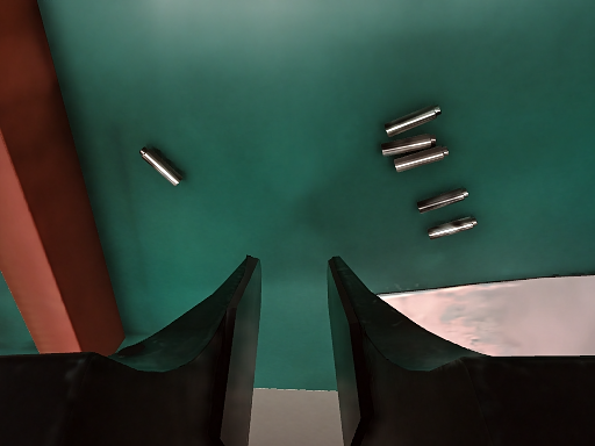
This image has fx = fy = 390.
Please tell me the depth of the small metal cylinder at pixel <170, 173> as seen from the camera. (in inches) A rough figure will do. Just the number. 7
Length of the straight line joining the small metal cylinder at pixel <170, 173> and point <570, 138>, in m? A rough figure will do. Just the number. 0.16
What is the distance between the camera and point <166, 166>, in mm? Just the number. 174
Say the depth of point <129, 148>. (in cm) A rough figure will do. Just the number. 18
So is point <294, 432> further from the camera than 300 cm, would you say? no
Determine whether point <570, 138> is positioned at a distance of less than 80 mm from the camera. no
